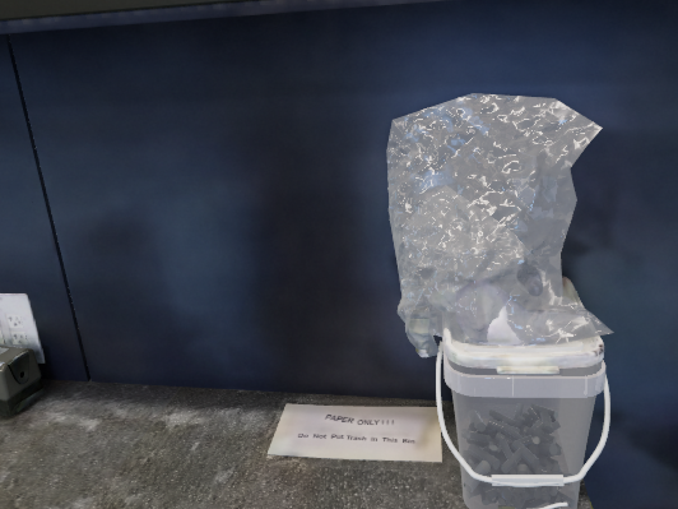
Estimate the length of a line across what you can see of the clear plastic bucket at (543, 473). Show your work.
Real size ≈ 20.4 cm
Opposite edges: (439, 424), (604, 446)
Apparent size = sqrt((604 - 439)^2 + (446 - 424)^2) = 166 px
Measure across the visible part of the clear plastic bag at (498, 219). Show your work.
Real size ≈ 33.7 cm
Opposite edges: (491, 94), (505, 345)
Apparent size = sqrt((505 - 491)^2 + (345 - 94)^2) = 251 px
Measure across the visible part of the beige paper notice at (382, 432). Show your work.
Real size ≈ 26.8 cm
Opposite edges: (276, 430), (440, 434)
Apparent size = sqrt((440 - 276)^2 + (434 - 430)^2) = 164 px
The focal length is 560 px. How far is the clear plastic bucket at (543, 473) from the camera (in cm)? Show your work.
Distance from the camera = focal length * real size / apparent size = 560 * 20.4 / 166 = 68.8 cm
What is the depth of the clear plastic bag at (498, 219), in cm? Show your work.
Distance from the camera = focal length * real size / apparent size = 560 * 33.7 / 251 = 75.2 cm
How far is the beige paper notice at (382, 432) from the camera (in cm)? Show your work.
Distance from the camera = focal length * real size / apparent size = 560 * 26.8 / 164 = 91.5 cm
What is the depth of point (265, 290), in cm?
96.2
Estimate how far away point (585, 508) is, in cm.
73.8
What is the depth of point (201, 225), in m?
0.945
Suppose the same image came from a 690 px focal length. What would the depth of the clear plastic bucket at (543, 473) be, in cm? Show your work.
Distance from the camera = focal length * real size / apparent size = 690 * 20.4 / 166 = 84.8 cm
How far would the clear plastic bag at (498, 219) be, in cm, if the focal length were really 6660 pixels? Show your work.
Distance from the camera = focal length * real size / apparent size = 6660 * 33.7 / 251 = 894.2 cm
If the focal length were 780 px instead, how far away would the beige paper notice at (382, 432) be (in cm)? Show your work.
Distance from the camera = focal length * real size / apparent size = 780 * 26.8 / 164 = 127.5 cm
